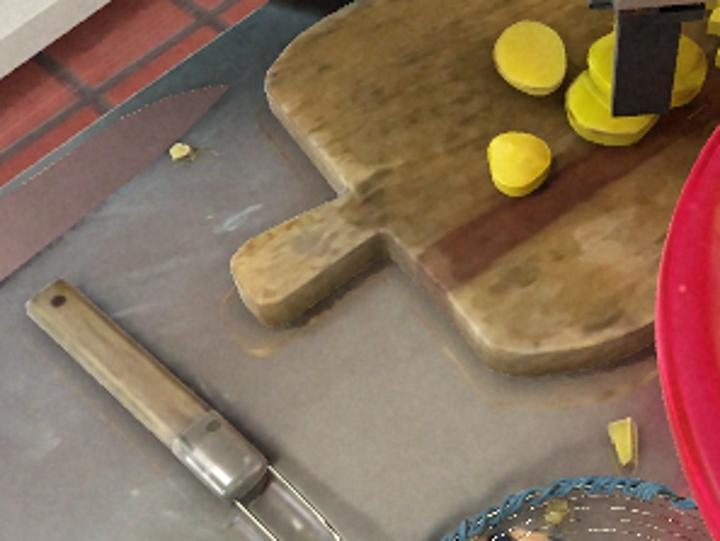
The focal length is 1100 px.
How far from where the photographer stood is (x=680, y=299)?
0.433 m

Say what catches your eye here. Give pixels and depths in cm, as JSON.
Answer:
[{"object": "large kitchen knife", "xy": [8, 221], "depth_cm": 64.6}, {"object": "wire skimmer", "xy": [151, 401], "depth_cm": 55.3}]

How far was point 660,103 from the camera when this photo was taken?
20.92 inches

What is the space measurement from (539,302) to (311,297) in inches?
4.75

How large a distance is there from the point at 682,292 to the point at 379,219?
7.83 inches

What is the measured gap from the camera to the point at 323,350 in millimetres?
576

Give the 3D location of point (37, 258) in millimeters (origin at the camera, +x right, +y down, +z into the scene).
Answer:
(-183, -8, 637)

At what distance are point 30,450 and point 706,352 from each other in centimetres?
33.5

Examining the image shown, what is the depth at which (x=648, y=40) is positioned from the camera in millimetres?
497

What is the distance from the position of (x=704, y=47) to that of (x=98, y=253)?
37.4 cm

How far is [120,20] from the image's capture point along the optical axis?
2117mm

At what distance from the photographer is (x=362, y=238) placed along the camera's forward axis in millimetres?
585

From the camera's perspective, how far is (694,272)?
1.440ft

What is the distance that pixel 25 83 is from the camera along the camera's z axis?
204.2 cm

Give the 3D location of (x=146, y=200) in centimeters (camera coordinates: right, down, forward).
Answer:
(-12.6, -4.2, 65.3)
